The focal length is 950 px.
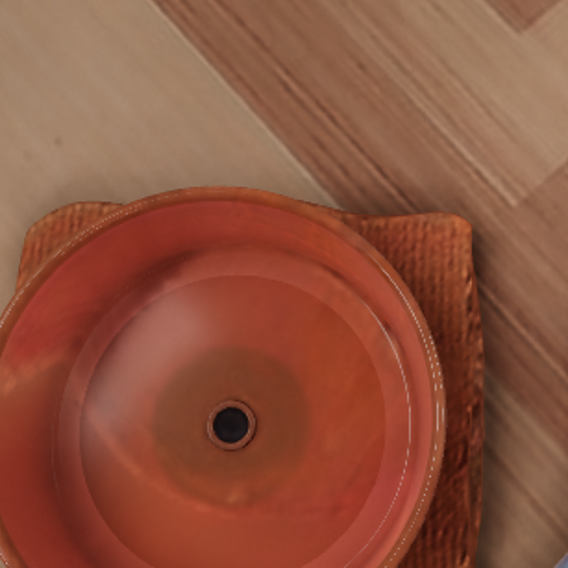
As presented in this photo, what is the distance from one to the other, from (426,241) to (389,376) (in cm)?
3.2

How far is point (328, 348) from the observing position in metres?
0.206

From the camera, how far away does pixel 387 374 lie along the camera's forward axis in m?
0.203

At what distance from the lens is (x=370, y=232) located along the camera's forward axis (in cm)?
21.4

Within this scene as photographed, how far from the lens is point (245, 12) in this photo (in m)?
0.239

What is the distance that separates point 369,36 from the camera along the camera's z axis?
23.3 centimetres

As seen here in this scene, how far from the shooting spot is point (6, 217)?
23.5 centimetres

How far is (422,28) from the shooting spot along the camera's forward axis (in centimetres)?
23.1

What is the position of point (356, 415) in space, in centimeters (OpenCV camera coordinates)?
(1.6, 2.8, 20.2)

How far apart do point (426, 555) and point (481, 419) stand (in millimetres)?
32

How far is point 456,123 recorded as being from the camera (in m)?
0.224

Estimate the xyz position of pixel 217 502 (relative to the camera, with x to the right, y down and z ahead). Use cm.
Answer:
(-1.4, 4.6, 20.2)

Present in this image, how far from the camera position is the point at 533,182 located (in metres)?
0.218

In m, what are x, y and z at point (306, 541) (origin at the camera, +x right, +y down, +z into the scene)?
(0.005, 0.053, 0.198)

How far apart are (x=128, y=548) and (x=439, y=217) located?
0.321 feet

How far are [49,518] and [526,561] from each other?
0.100m

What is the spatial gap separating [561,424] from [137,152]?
4.66 inches
